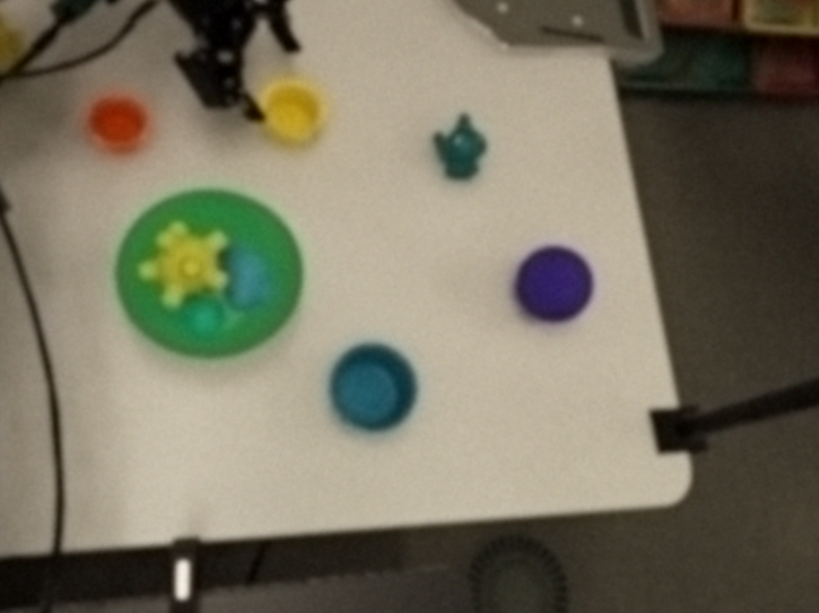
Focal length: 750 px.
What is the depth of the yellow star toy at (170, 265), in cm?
64.1
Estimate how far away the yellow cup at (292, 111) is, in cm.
77.3
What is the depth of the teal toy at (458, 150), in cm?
81.4
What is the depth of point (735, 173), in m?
1.823
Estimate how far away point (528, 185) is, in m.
0.850
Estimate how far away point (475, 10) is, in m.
0.897
